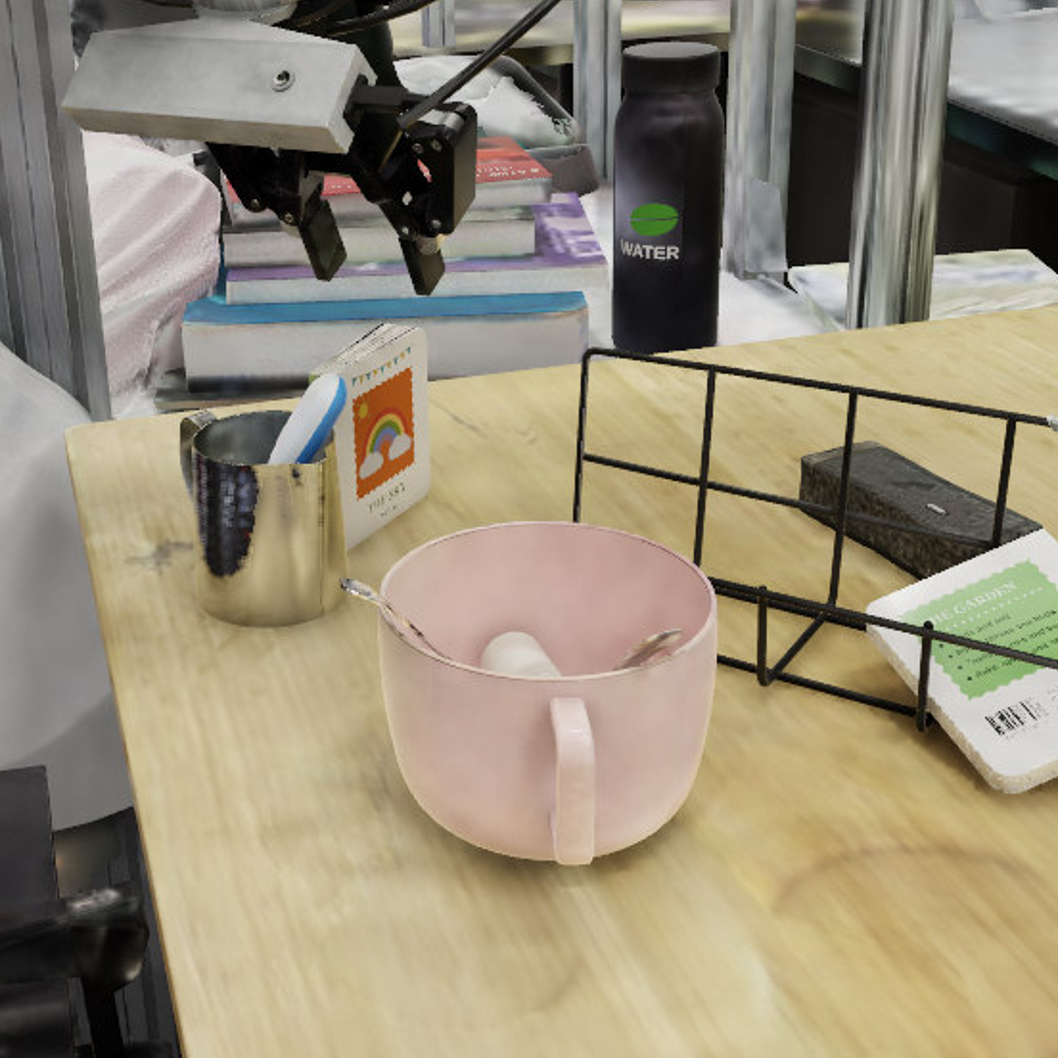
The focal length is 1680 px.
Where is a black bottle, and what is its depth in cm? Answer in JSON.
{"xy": [685, 104], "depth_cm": 119.8}
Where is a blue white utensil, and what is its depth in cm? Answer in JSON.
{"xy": [321, 395], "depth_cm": 79.4}
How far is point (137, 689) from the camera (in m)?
0.759
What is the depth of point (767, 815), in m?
0.645
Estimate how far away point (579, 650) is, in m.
0.704
